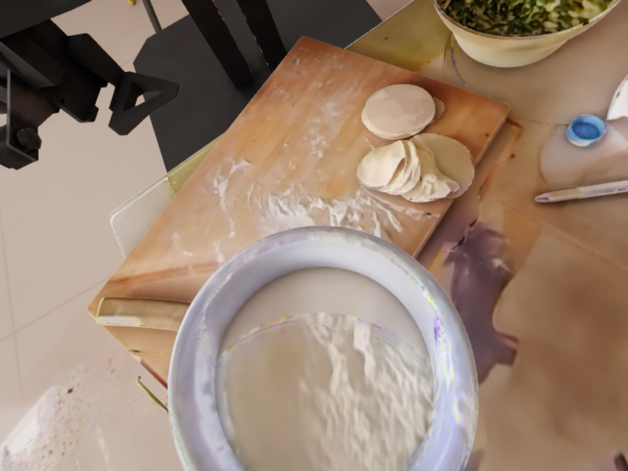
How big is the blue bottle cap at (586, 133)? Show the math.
True span ≈ 3.7 cm
Endpoints: (586, 114), (586, 146)
Span in pixels = 146 - 114 = 32 px
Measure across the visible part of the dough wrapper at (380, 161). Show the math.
True span ≈ 5.9 cm
Endpoints: (365, 186), (392, 144)
Span in pixels = sqrt((392 - 365)^2 + (186 - 144)^2) = 50 px
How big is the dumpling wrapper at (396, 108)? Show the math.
True span ≈ 8.3 cm
Endpoints: (364, 108), (434, 108)
Span in pixels = 434 - 364 = 70 px
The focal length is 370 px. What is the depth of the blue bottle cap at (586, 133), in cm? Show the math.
Depth = focal length * true span / span in pixels = 370 * 3.7 / 32 = 42.8 cm
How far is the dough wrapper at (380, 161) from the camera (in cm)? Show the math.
Depth = focal length * true span / span in pixels = 370 * 5.9 / 50 = 43.7 cm
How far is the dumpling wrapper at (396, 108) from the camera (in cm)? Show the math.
Depth = focal length * true span / span in pixels = 370 * 8.3 / 70 = 43.9 cm
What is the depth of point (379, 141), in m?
0.443
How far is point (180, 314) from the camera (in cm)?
40.5
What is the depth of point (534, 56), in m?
0.422
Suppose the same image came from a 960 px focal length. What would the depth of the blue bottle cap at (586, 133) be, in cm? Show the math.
Depth = focal length * true span / span in pixels = 960 * 3.7 / 32 = 111.0 cm
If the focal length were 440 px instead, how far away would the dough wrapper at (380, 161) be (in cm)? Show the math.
Depth = focal length * true span / span in pixels = 440 * 5.9 / 50 = 51.9 cm
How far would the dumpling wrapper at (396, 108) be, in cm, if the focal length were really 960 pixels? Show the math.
Depth = focal length * true span / span in pixels = 960 * 8.3 / 70 = 113.8 cm
